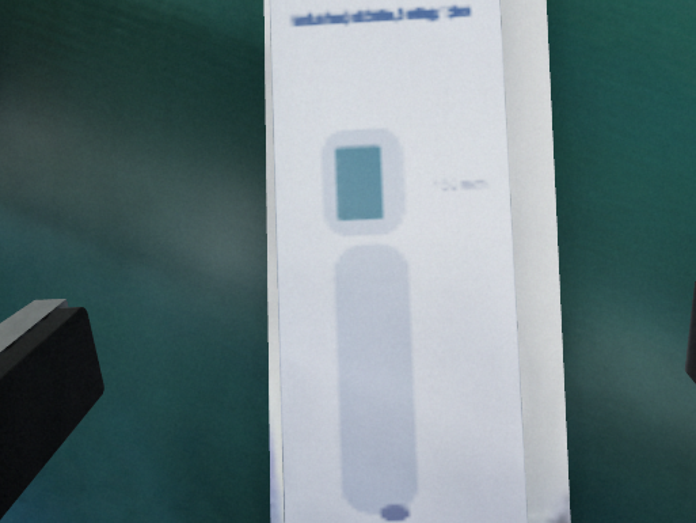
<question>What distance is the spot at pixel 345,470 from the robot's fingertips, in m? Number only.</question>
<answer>0.061</answer>
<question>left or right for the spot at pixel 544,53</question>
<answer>right</answer>
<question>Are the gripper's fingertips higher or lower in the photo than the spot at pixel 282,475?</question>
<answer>higher</answer>
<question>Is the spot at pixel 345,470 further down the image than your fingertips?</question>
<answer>yes</answer>
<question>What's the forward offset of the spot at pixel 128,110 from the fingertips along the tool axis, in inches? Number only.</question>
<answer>4.7</answer>
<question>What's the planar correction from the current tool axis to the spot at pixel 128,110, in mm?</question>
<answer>left: 78, then up: 14</answer>
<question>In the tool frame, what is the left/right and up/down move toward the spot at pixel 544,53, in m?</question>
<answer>right: 0.042, then up: 0.030</answer>
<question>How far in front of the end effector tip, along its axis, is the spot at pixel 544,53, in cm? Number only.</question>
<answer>12.2</answer>
